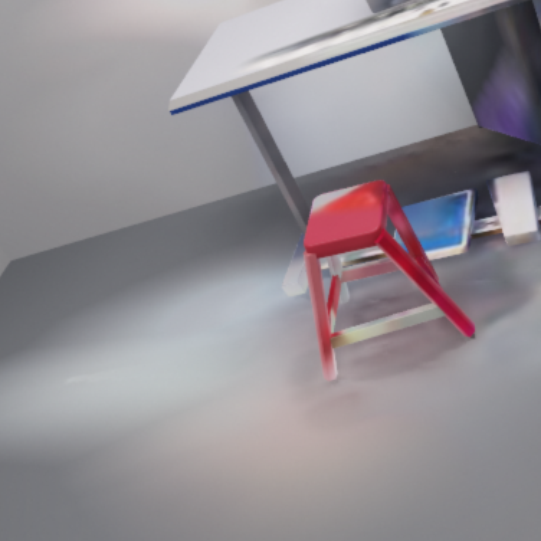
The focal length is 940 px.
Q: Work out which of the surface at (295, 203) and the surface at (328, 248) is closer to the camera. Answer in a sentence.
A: The surface at (295, 203) and the surface at (328, 248) differ in depth, and the closer of them is the surface at (328, 248).
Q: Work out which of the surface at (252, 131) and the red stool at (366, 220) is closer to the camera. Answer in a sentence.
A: The surface at (252, 131) and the red stool at (366, 220) differ in depth, and the closer of them is the red stool at (366, 220).
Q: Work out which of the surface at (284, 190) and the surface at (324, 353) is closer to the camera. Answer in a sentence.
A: The surface at (284, 190) and the surface at (324, 353) differ in depth, and the closer of them is the surface at (324, 353).
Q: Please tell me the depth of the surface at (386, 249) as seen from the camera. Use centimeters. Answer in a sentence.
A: In camera coordinates, the surface at (386, 249) has a depth of 257 cm.
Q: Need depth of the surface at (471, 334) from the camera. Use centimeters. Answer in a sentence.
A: The image puts the surface at (471, 334) at a depth of 270 cm.
